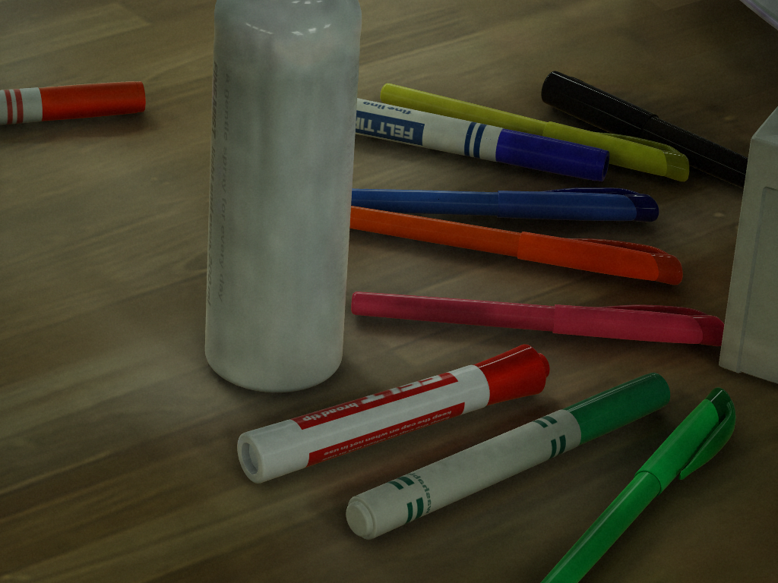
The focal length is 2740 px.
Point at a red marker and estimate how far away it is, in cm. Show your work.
Pixel: (258, 452)
Edges: (240, 462), (486, 379)
Size in pixels = √((486 - 240)² + (462 - 379)²) = 260 px
True size ≈ 9.3 cm
Distance from the camera = focal length × true size / size in pixels = 2740 × 9.3 / 260 = 98.0 cm
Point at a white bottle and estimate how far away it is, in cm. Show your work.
Pixel: (260, 65)
Edges: (209, 193), (351, 197)
Size in pixels = √((351 - 209)² + (197 - 193)²) = 142 px
True size ≈ 4.9 cm
Distance from the camera = focal length × true size / size in pixels = 2740 × 4.9 / 142 = 94.5 cm
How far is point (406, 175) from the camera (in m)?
1.10
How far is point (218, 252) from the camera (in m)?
0.94
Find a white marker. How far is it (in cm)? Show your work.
Pixel: (403, 492)
Edges: (454, 454), (471, 494)
Size in pixels = √((471 - 454)² + (494 - 454)²) = 43 px
True size ≈ 1.4 cm
Distance from the camera = focal length × true size / size in pixels = 2740 × 1.4 / 43 = 89.2 cm
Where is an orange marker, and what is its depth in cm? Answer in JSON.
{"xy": [452, 235], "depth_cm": 104.8}
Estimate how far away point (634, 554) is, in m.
0.89
